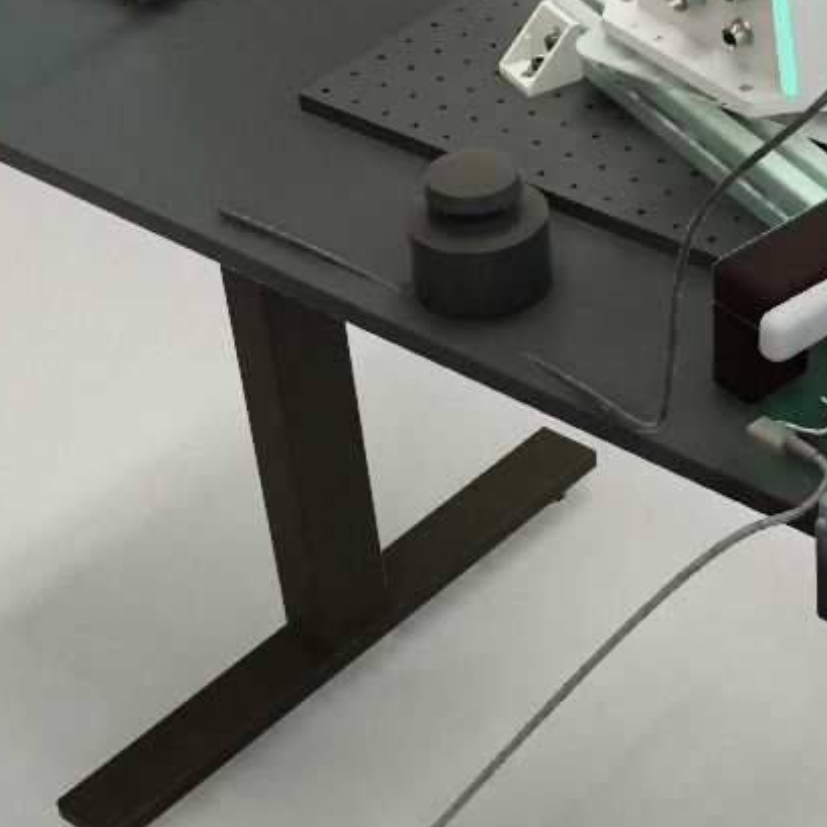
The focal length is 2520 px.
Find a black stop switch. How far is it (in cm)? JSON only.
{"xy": [462, 241], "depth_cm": 137.1}
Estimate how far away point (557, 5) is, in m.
1.581
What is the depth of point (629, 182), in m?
1.481
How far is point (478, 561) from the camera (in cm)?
228.4
